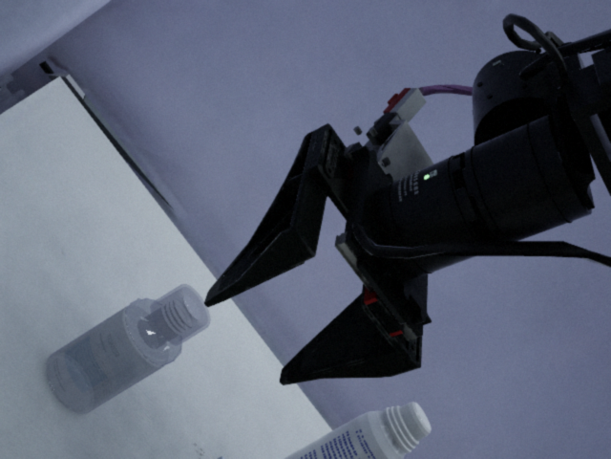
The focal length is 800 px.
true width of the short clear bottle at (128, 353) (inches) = 1.7
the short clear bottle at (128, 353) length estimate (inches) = 3.1
